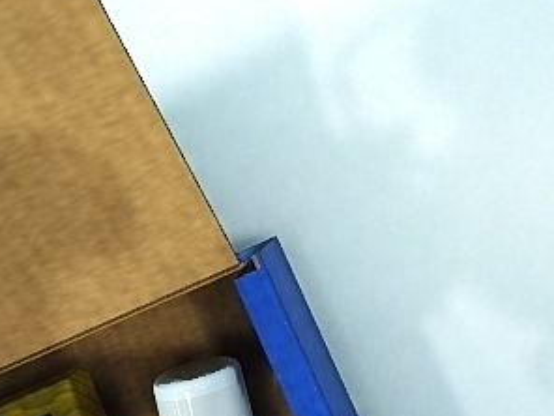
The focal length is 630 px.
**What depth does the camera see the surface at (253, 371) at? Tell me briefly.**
Roughly 221 millimetres from the viewpoint.

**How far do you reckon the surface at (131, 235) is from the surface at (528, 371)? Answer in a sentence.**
That's roughly 145 millimetres.

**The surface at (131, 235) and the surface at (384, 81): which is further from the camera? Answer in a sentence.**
The more distant is the surface at (384, 81).

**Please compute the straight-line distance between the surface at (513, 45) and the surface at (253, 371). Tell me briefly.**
Estimated: 140 millimetres.

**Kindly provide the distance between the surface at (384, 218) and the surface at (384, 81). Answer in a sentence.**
That's roughly 46 millimetres.

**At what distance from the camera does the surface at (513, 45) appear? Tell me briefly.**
Depth: 216 millimetres.

